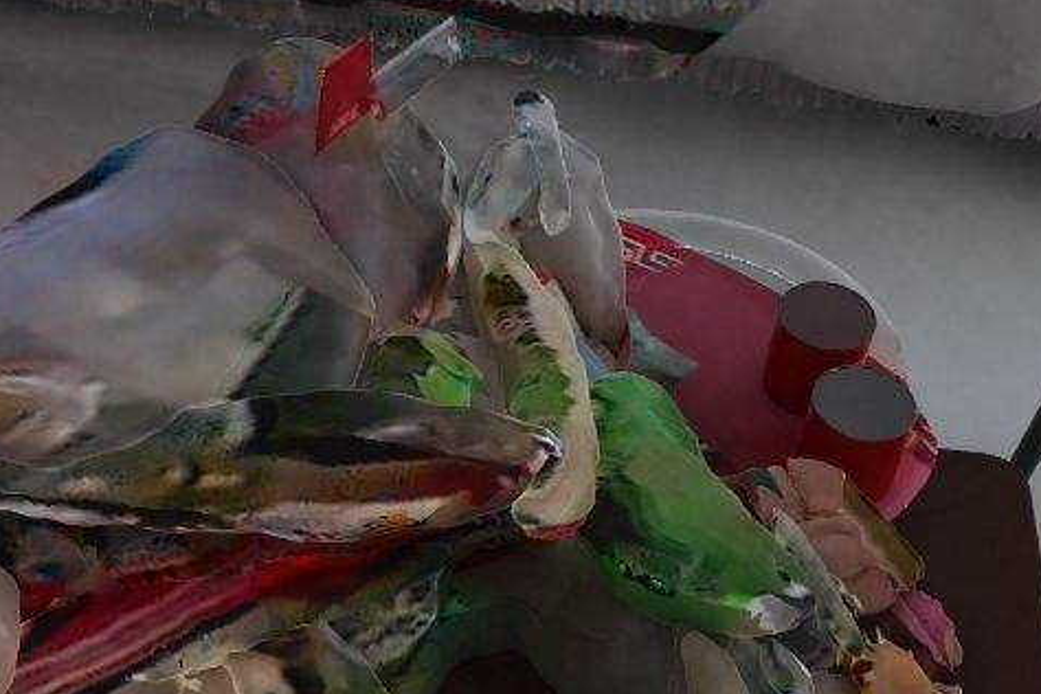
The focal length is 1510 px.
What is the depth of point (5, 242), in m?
0.788
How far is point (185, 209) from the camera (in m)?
0.832
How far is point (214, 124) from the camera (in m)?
0.881
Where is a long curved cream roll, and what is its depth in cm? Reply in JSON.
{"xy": [556, 504], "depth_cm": 75.4}
